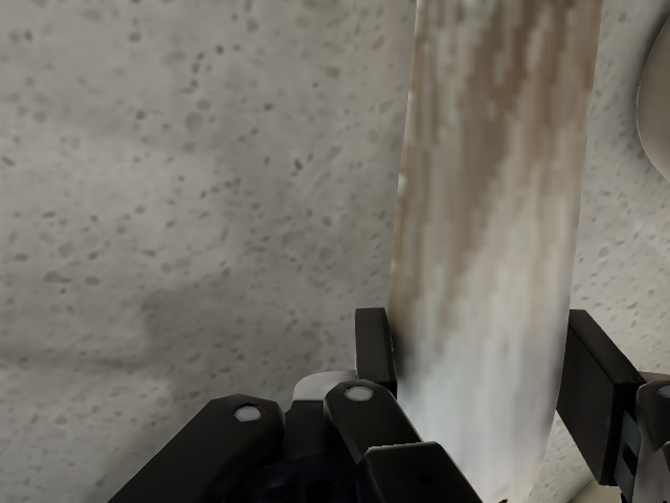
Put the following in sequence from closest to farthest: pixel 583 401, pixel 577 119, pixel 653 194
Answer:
pixel 577 119
pixel 583 401
pixel 653 194

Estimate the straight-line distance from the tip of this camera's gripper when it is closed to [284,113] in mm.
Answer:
72

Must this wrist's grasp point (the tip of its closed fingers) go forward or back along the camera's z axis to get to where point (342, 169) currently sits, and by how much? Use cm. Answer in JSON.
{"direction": "forward", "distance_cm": 2.4}

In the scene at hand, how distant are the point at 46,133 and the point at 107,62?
2.1cm

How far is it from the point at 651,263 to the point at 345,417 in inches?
7.59

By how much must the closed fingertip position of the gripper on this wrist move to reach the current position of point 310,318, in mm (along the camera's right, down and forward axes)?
(-38, -3, 47)

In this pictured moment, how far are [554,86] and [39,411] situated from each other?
0.513 feet

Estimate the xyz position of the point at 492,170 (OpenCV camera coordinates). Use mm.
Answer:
(27, -14, 128)

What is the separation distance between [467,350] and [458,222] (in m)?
0.027

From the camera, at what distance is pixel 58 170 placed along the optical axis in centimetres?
16.7

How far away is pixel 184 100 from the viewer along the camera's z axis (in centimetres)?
17.0

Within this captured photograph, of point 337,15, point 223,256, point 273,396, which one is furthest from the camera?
point 273,396

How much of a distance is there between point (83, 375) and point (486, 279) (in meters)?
0.118

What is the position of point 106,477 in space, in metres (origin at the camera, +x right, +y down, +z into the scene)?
(-0.069, 0.068, 0.221)

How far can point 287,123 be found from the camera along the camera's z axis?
183 mm

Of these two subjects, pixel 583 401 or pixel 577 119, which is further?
pixel 583 401

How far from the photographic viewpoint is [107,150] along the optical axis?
16.9cm

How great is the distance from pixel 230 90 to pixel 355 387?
0.082 m

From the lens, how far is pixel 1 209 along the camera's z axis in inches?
6.56

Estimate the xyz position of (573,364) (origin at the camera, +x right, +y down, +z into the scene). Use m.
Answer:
(0.050, 0.024, 0.156)

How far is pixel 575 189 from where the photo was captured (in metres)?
0.135

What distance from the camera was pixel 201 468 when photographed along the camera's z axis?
106mm

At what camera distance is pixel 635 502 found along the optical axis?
0.120m

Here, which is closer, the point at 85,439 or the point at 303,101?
the point at 303,101

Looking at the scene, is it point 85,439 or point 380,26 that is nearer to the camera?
point 380,26

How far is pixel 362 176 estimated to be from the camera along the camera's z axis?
20.1 centimetres

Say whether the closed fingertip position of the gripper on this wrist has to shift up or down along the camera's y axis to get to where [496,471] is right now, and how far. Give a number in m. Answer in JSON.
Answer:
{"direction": "down", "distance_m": 0.024}
